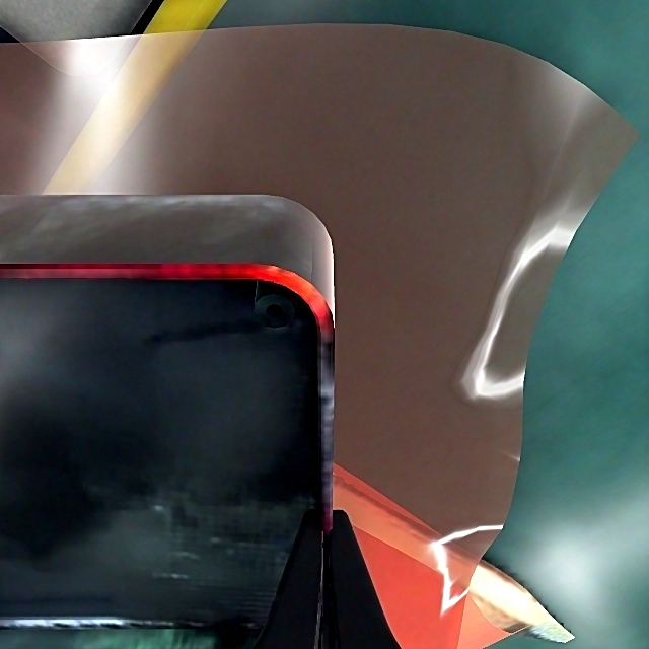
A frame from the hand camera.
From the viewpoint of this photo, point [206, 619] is 17.5 cm away.
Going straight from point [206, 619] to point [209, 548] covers 3.3 cm.
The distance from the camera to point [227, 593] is 16.7 cm.
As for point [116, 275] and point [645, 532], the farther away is point [645, 532].
